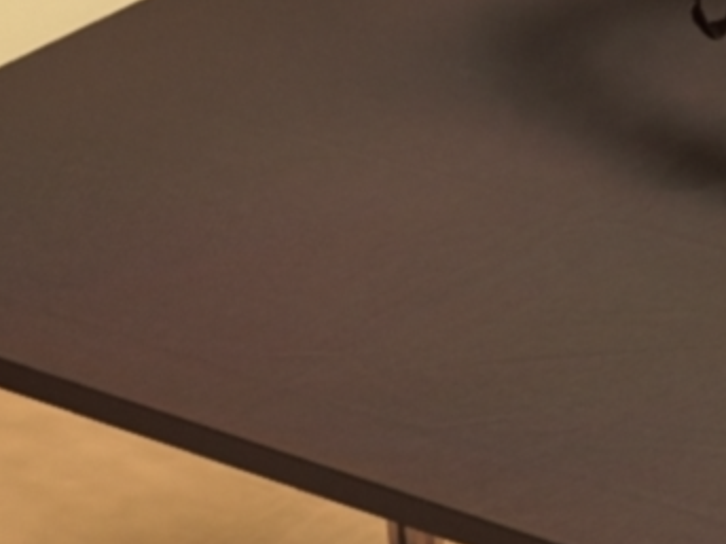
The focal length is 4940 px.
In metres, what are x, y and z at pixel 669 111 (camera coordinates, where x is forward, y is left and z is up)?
(4.255, -0.265, 0.139)

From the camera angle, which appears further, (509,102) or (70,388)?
(509,102)

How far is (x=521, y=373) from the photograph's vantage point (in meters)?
3.82

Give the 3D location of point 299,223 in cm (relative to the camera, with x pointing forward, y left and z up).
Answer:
(412.3, 5.3, 4.1)

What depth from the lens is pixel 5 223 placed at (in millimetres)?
4187

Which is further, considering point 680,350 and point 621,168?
point 621,168

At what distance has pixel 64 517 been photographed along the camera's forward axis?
564.8cm

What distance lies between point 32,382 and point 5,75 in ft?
2.05

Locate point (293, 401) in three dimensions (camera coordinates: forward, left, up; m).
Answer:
(3.819, 0.054, -0.100)

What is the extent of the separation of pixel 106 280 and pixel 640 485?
615mm

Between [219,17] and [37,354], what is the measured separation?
2.293 feet

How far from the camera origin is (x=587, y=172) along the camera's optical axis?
163.59 inches

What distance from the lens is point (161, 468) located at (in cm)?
573.4

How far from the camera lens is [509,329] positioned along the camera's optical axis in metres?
3.90

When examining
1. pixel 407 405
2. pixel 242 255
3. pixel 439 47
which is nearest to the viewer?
pixel 407 405

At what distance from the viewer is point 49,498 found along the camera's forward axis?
569.5 centimetres

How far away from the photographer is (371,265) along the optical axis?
4031 millimetres

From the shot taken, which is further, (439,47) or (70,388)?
(439,47)

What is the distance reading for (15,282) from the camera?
160.43 inches

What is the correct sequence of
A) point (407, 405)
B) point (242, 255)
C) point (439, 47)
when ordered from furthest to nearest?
point (439, 47) > point (242, 255) > point (407, 405)

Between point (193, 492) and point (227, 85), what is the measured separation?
1329 mm

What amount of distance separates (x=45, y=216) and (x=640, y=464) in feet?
2.41

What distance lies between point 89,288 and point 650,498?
63.5 cm
